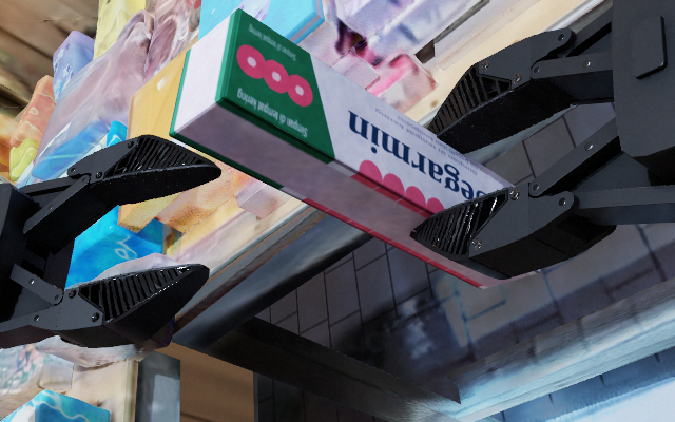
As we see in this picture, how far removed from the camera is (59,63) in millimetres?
1252

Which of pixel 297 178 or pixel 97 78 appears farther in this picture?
pixel 97 78

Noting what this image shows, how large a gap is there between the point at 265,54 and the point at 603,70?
0.13 meters

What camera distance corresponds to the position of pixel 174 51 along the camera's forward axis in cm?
92.3

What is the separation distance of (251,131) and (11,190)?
0.698 ft

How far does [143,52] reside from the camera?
982mm

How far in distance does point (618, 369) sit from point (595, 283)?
0.557 ft

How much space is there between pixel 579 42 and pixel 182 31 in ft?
2.33

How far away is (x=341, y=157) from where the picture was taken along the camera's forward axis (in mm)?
300

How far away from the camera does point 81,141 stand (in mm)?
907

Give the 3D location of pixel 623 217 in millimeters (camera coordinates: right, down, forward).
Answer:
(102, 2, 266)

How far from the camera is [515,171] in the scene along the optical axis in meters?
1.62

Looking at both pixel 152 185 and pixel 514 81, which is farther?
pixel 152 185

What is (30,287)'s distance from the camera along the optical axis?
1.320ft

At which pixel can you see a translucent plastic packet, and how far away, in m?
(107, 92), 0.922 m

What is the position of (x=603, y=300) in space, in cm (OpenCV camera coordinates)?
(48.1, 16.1, 135.4)

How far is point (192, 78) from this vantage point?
29.4 cm

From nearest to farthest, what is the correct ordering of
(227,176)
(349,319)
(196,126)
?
(196,126), (227,176), (349,319)
